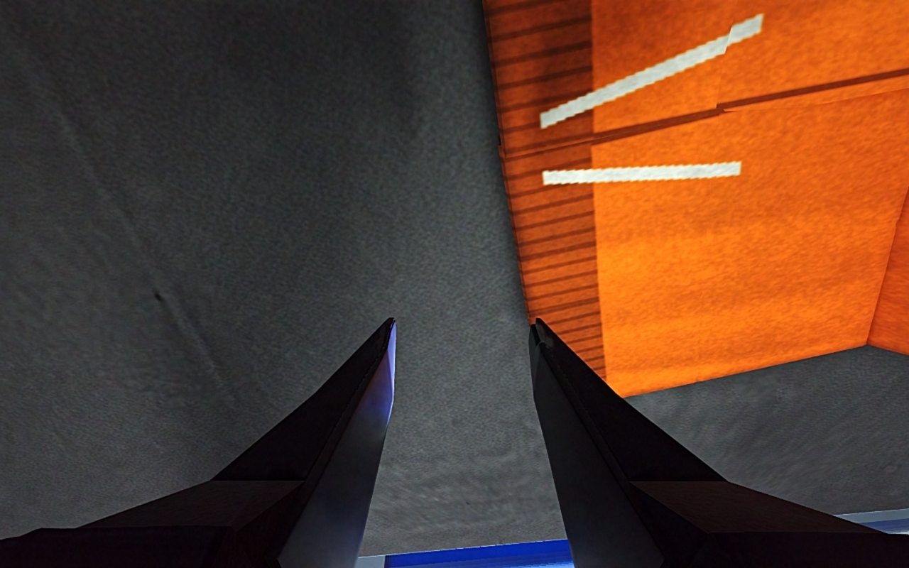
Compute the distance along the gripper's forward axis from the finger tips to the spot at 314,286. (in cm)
6.0

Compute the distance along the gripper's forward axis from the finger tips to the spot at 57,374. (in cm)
5.5

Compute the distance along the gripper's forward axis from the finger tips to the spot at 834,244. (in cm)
6.2

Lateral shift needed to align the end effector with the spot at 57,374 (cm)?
left: 19.5

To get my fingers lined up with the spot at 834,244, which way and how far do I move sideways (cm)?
right: 15.5

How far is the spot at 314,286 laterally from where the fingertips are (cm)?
left: 6.4

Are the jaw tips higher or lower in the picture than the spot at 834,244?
lower

